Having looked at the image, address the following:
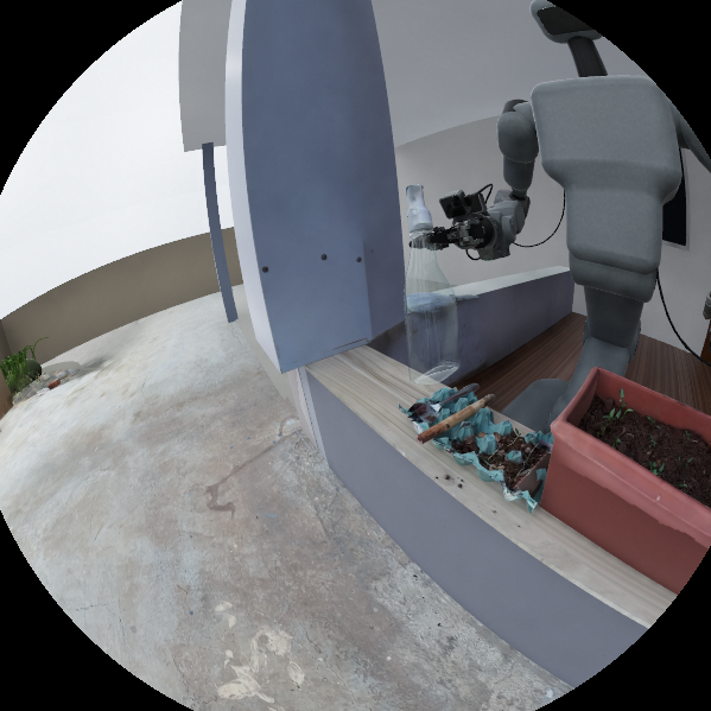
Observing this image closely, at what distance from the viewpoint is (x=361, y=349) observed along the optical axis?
0.846 m

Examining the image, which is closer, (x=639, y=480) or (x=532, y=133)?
(x=639, y=480)

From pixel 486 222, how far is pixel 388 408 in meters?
0.410

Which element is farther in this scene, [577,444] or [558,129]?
[558,129]

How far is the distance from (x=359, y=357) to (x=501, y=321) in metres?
1.208

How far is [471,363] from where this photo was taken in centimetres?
150.1

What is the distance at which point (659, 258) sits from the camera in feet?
0.762

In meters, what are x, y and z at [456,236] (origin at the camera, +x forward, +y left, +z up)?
(0.341, -0.141, 0.167)

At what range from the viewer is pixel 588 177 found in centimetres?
28.0

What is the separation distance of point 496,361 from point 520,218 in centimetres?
130.0

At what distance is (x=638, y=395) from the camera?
0.232 m

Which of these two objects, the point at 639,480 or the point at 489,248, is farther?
the point at 489,248

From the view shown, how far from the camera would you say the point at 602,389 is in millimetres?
282

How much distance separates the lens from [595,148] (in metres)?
0.234

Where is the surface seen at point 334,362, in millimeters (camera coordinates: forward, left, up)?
(783, 61, -20)

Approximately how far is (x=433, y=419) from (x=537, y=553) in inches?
11.09

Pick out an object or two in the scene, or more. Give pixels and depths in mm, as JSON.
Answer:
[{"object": "steel fork", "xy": [421, 414], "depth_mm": 462}, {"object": "clear spray bottle", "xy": [437, 319], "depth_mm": 328}, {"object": "wooden stick", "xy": [433, 435], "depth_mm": 396}, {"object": "terracotta planter", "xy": [596, 492], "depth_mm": 186}]

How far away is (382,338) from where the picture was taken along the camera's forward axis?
1101 mm
